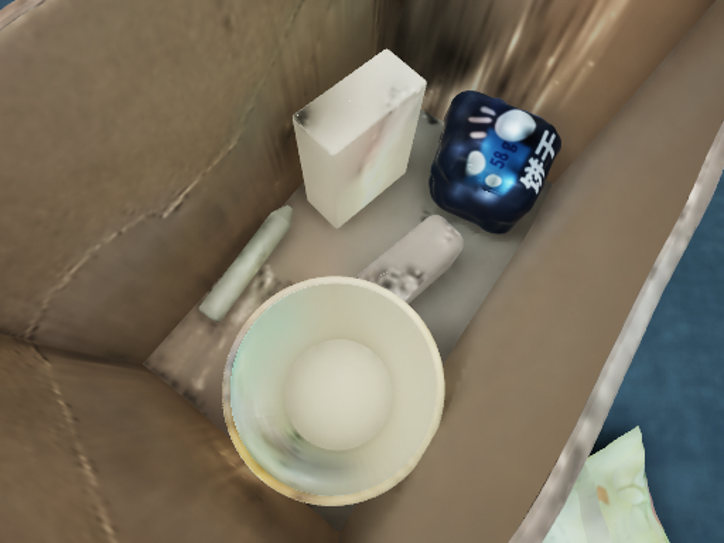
camera range to the small rounded block at pixel <422, 259>:
0.20 metres
the point at <276, 526> camera depth:
0.15 metres
the blue packet at pixel <497, 173> depth from viewpoint:
0.20 metres
est. distance the blue packet at pixel <497, 173> to the stick at pixel <266, 242>:
0.12 metres
sensor-to-paper cup at pixel <352, 388> distance:
0.21 metres
the rectangular block at pixel <369, 139> depth:
0.18 metres
